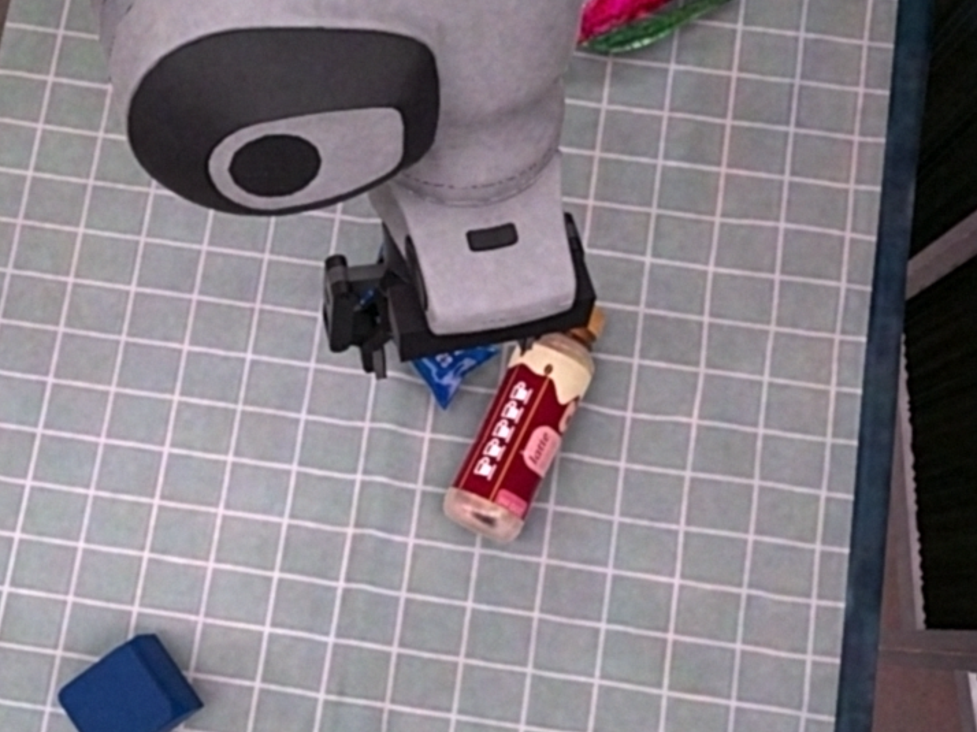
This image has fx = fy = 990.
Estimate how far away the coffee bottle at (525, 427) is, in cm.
66.8
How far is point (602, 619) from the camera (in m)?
0.685
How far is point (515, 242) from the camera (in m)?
0.416
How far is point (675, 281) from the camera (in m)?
0.721
